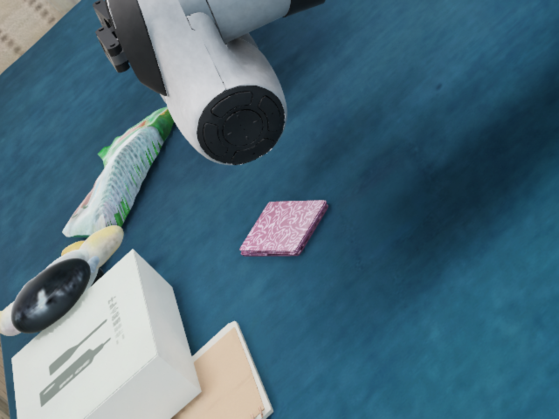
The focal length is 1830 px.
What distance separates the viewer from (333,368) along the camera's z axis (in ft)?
4.82

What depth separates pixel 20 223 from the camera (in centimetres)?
209.1

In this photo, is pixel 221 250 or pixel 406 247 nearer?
pixel 406 247

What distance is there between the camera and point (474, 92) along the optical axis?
1.60m

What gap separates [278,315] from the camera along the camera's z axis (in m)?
1.58

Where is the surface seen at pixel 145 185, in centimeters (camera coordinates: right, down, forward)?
(-14.1, -2.5, 193.1)

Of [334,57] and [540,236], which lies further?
[334,57]

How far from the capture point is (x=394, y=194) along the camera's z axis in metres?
1.58

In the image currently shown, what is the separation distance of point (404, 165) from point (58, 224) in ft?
1.80

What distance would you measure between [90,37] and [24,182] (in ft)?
0.85

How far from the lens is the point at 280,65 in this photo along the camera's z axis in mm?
1896

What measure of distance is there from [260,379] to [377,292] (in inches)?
4.93

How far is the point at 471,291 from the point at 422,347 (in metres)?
0.06

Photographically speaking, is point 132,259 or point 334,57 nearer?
point 132,259

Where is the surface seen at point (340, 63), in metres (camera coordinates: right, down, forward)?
(0.060, -0.144, 1.808)

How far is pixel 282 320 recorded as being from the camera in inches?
61.76

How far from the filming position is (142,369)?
1.55m
